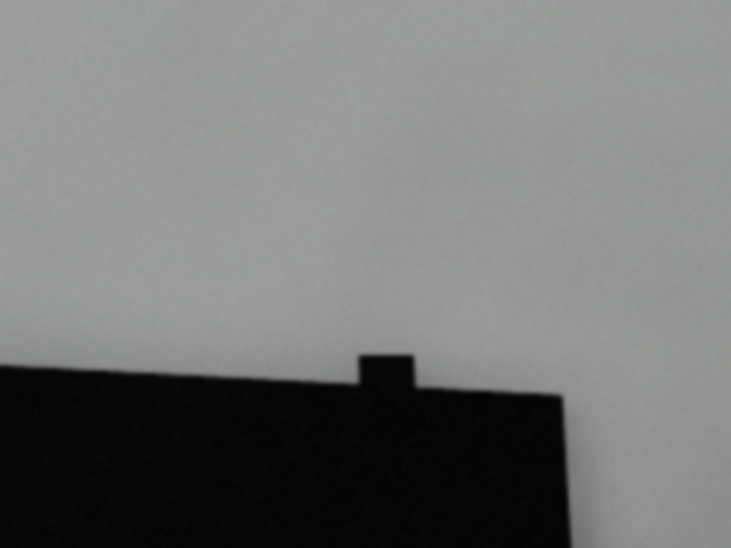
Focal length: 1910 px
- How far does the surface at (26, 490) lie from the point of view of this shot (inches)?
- ~5.2 in
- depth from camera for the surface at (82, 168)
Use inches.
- ~5.7 in
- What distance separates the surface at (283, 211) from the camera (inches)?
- ~5.7 in
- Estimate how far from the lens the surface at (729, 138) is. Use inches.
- ~5.8 in
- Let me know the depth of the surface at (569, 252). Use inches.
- ~5.7 in
